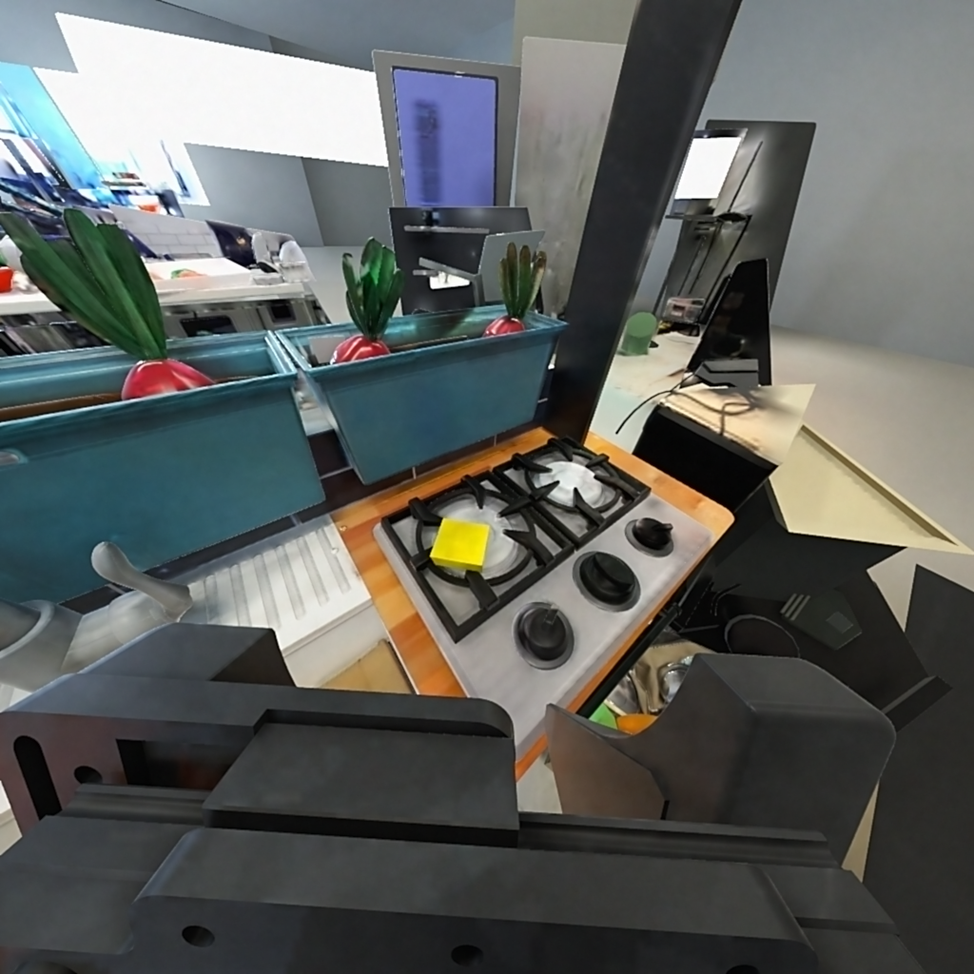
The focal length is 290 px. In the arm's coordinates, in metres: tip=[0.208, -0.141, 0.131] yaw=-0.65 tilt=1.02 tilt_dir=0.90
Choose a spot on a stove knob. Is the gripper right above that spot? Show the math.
Stove knob: at (535, 623)
Going straight down, the gripper lands at: (473, 733)
Gap right in the picture ≈ 0.042 m
Gap up in the picture ≈ 0.062 m
Picture right, in the arm's axes = (cos(yaw), sin(yaw)) = (cos(-0.65), sin(-0.65)) = (0.796, -0.605)
Picture up, in the arm's axes = (-sin(yaw), cos(yaw)) = (0.605, 0.796)
Move = gap right × picture right + gap up × picture up = 0.042 × (0.796, -0.605) + 0.062 × (0.605, 0.796) = (0.071, 0.024) m
Goal = tip + move = (0.208, -0.141) + (0.071, 0.024) = (0.279, -0.117) m
Length of the move = √(0.071² + 0.024²) = 0.075 m
Lined up (within 0.02 m)? 0.075 ≥ 0.02, so no
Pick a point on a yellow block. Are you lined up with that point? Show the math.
Yellow block: at (468, 541)
Going straight down, the gripper lands at: (473, 733)
Gap right in the picture ≈ -0.014 m
Gap up in the picture ≈ 0.110 m
Picture right, in the arm's axes = (cos(yaw), sin(yaw)) = (cos(-0.65), sin(-0.65)) = (0.796, -0.605)
Picture up, in the arm's axes = (-sin(yaw), cos(yaw)) = (0.605, 0.796)
Move = gap right × picture right + gap up × picture up = -0.014 × (0.796, -0.605) + 0.110 × (0.605, 0.796) = (0.055, 0.096) m
Goal = tip + move = (0.208, -0.141) + (0.055, 0.096) = (0.263, -0.045) m
Length of the move = √(0.055² + 0.096²) = 0.111 m
Lined up (within 0.02 m)? 0.111 ≥ 0.02, so no
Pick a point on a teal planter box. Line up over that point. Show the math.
Teal planter box: at (466, 397)
Going straight down, the gripper lands at: (473, 733)
Gap right in the picture ≈ -0.028 m
Gap up in the picture ≈ 0.247 m
Picture right, in the arm's axes = (cos(yaw), sin(yaw)) = (cos(-0.65), sin(-0.65)) = (0.796, -0.605)
Picture up, in the arm's axes = (-sin(yaw), cos(yaw)) = (0.605, 0.796)
Move = gap right × picture right + gap up × picture up = -0.028 × (0.796, -0.605) + 0.247 × (0.605, 0.796) = (0.127, 0.214) m
Goal = tip + move = (0.208, -0.141) + (0.127, 0.214) = (0.335, 0.073) m
Length of the move = √(0.127² + 0.214²) = 0.249 m
Already lined up (within 0.02 m)? 0.249 ≥ 0.02, so no
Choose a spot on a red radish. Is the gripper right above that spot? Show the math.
Red radish: at (124, 295)
Going straight down, the gripper lands at: (473, 733)
Gap right in the picture ≈ -0.209 m
Gap up in the picture ≈ 0.151 m
Picture right, in the arm's axes = (cos(yaw), sin(yaw)) = (cos(-0.65), sin(-0.65)) = (0.796, -0.605)
Picture up, in the arm's axes = (-sin(yaw), cos(yaw)) = (0.605, 0.796)
Move = gap right × picture right + gap up × picture up = -0.209 × (0.796, -0.605) + 0.151 × (0.605, 0.796) = (-0.075, 0.247) m
Goal = tip + move = (0.208, -0.141) + (-0.075, 0.247) = (0.133, 0.106) m
Length of the move = √((-0.075)² + 0.247²) = 0.258 m
Lined up (within 0.02 m)? 0.258 ≥ 0.02, so no
